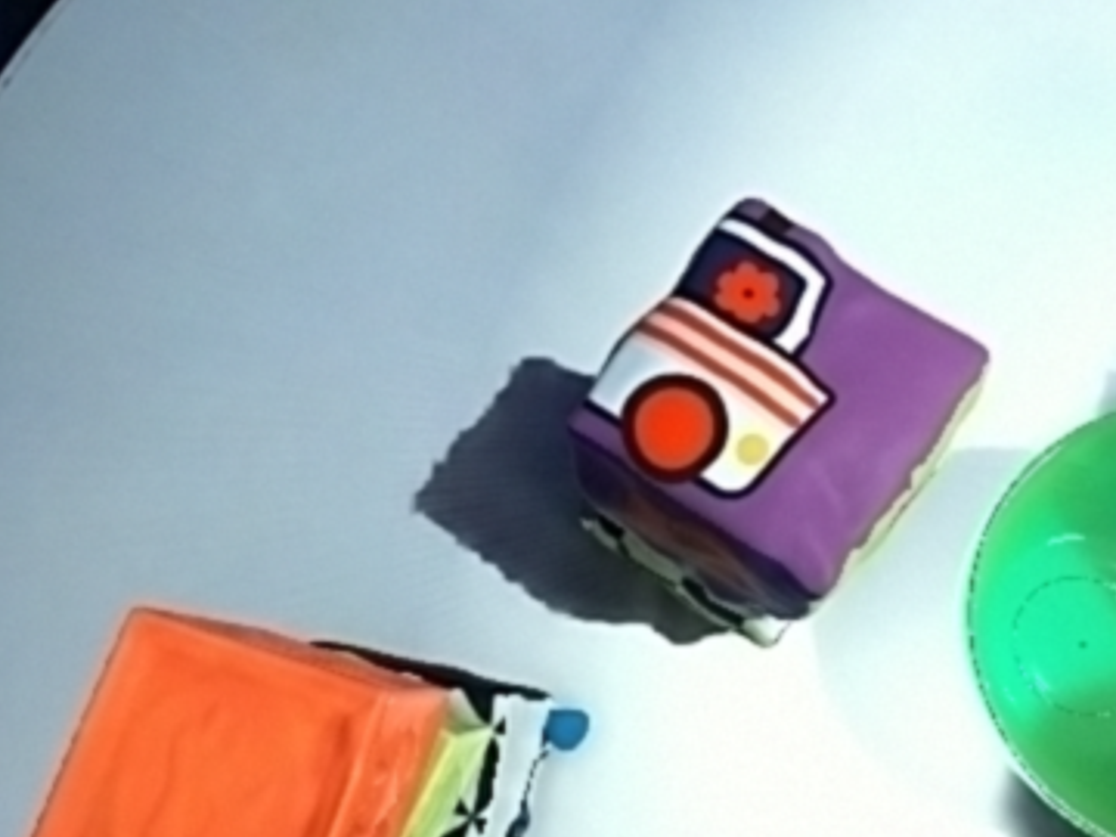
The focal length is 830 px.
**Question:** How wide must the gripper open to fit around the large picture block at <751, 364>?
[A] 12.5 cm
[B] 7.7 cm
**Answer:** [B]

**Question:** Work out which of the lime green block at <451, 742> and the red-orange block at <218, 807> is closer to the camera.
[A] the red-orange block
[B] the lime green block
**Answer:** [A]

